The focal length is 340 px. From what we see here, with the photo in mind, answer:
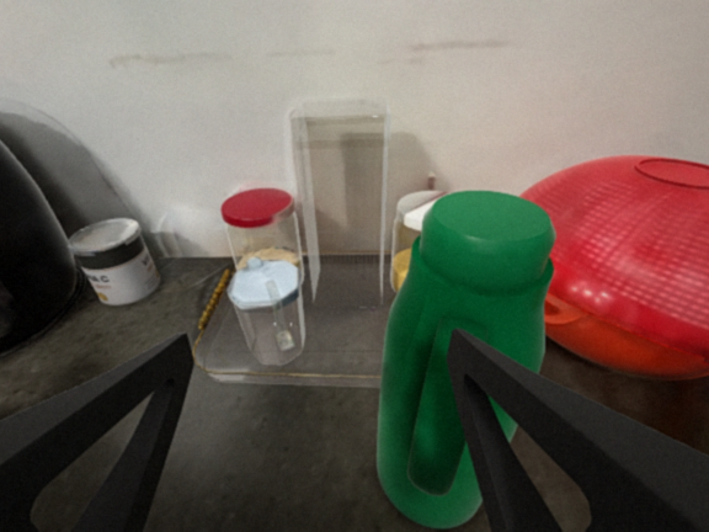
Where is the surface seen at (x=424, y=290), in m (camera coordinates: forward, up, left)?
(0.173, -0.012, -0.034)

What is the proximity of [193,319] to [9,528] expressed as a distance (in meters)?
0.47

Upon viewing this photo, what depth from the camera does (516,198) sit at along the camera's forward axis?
0.18m

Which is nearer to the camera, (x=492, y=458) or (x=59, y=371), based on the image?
(x=492, y=458)

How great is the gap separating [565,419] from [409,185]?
511mm

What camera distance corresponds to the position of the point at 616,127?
502mm

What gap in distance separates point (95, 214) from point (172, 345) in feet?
2.08

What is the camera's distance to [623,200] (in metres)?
0.33

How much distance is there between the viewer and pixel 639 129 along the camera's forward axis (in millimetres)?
505

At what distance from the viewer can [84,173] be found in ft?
1.73

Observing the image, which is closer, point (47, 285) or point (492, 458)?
point (492, 458)

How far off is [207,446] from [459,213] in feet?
1.10

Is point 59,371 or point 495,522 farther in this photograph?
point 59,371

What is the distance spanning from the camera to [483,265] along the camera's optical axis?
0.492ft

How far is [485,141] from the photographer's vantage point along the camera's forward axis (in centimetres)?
51.0

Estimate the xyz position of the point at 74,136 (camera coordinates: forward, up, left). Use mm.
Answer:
(494, 200, 432)

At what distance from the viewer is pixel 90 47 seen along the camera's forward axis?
42.9cm
